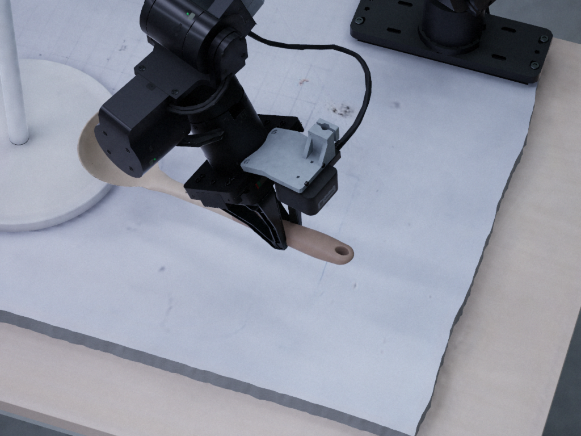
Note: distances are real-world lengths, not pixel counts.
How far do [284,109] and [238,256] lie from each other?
187 mm

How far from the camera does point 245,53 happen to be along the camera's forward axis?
1.666 metres

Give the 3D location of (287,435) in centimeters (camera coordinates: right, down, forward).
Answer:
(-0.2, 19.3, 181.7)

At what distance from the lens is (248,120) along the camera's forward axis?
1736 mm

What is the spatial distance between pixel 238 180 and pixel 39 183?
28.8 cm

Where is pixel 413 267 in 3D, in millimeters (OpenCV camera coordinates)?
(116, 46, 1909)

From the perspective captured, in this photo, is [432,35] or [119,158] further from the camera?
[432,35]

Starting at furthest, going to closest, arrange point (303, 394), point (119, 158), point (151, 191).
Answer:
point (151, 191)
point (303, 394)
point (119, 158)

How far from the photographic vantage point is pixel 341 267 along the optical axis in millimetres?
1908

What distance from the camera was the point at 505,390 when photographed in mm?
1850

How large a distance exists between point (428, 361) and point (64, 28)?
1.770 feet

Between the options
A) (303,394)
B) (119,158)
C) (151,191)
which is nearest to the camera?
(119,158)

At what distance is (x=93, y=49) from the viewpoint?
6.797 ft

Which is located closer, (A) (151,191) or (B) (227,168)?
(B) (227,168)

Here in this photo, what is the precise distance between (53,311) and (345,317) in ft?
0.880

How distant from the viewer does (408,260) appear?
191.4cm

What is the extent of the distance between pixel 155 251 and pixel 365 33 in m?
0.337

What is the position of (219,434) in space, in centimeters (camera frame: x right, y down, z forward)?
(-6.3, 19.3, 181.7)

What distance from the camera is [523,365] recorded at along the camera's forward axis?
1.868m

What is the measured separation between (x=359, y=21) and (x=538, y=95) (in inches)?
7.78

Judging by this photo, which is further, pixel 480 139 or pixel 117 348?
pixel 480 139

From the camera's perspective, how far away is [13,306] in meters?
1.873

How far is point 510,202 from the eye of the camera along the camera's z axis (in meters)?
1.985
